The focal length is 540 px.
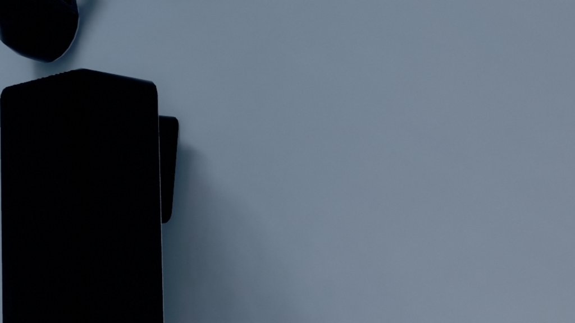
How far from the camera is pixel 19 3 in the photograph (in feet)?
0.505

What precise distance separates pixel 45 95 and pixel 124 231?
0.048m

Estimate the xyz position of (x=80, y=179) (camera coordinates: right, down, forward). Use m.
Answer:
(-0.060, 0.005, 0.157)

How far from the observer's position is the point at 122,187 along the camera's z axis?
0.167 meters

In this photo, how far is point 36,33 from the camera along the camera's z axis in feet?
0.761

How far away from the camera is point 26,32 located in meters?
0.230

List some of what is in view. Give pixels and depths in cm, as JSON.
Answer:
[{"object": "black power adapter", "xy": [103, 133], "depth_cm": 16.2}]

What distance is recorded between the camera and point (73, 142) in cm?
15.8

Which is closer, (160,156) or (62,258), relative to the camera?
(62,258)

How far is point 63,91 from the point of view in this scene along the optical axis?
0.162m

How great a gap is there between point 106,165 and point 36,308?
1.97 inches

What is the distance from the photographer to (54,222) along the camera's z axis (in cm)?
16.3

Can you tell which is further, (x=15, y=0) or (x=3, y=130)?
(x=3, y=130)

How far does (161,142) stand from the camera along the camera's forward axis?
195mm

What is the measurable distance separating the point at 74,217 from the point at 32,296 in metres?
0.033

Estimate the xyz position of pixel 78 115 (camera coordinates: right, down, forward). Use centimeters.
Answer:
(-6.1, -1.3, 15.8)

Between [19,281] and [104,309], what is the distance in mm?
35

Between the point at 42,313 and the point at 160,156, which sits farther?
the point at 160,156
